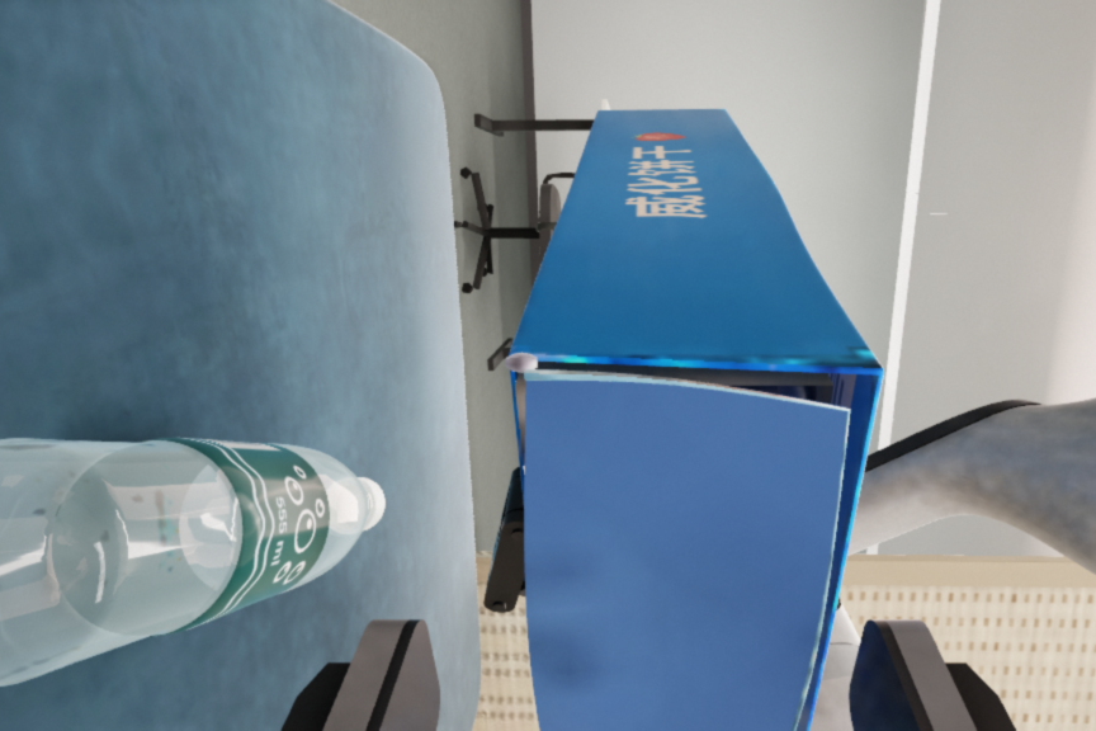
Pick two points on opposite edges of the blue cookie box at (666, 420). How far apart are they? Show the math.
True size ≈ 4.9 cm
Opposite edges: (515, 420), (875, 420)
Apparent size = 875 - 515 = 360 px
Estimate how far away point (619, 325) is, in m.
0.098
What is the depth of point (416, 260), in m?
0.586
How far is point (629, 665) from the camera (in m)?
0.111
